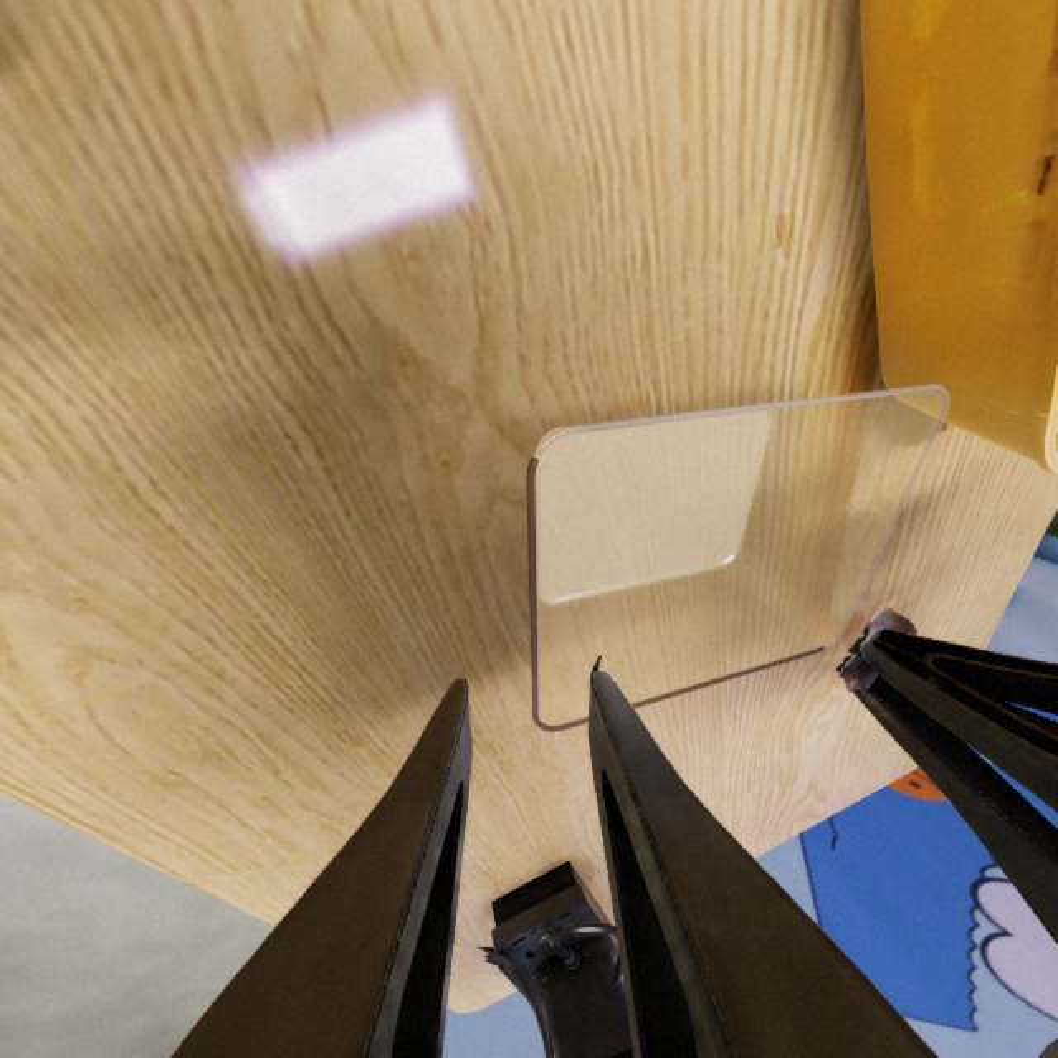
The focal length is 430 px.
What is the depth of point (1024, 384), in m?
0.129
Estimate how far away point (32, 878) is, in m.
1.116
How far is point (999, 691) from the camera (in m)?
0.108
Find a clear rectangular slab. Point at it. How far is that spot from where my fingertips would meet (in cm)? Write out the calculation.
Where the fingertips would meet: pixel (529, 696), depth ≈ 10.0 cm
Clear rectangular slab: pixel (721, 514), depth ≈ 19.2 cm
Ahead = object depth - fingertip depth = 19.2 - 10.0 = 9.2 cm
Right of the fingertips ≈ 8.6 cm
Down from the fingertips ≈ -4.4 cm
Distance = √(ahead² + right² + down²) = √(9.2² + 8.6² + (-4.4)²) = 13.3 cm
